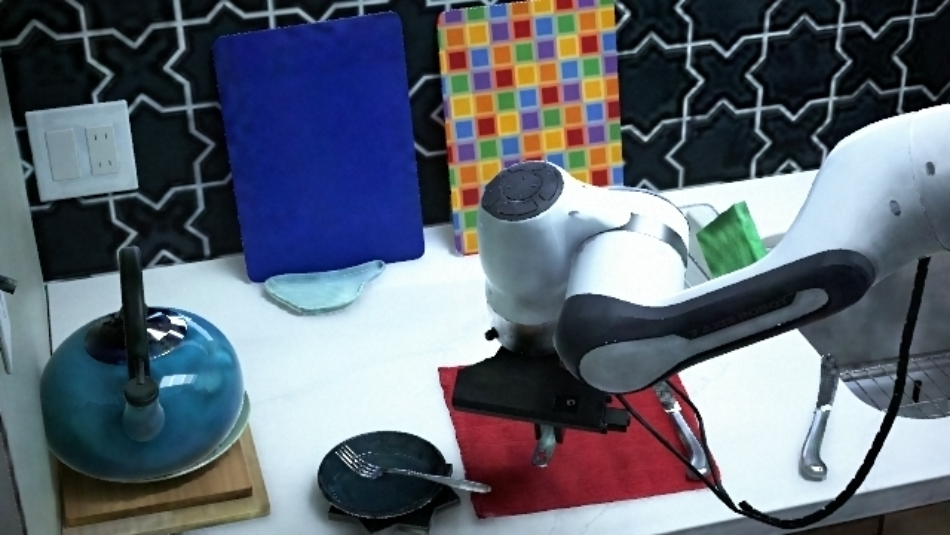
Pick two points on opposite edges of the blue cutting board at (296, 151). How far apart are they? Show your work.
Physical size ≈ 22.7 cm
Endpoints: (230, 161), (412, 134)
Size in the image = √((412 - 230)² + (161 - 134)²) = 184 px
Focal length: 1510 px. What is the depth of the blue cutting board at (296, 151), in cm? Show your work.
Distance = focal length · physical size / size in the image = 1510 · 22.7 / 184 = 186.3 cm
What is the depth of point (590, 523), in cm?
148.5
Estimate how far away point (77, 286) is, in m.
1.881
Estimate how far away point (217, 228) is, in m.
1.913
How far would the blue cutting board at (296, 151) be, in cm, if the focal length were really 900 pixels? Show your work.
Distance = focal length · physical size / size in the image = 900 · 22.7 / 184 = 111.0 cm
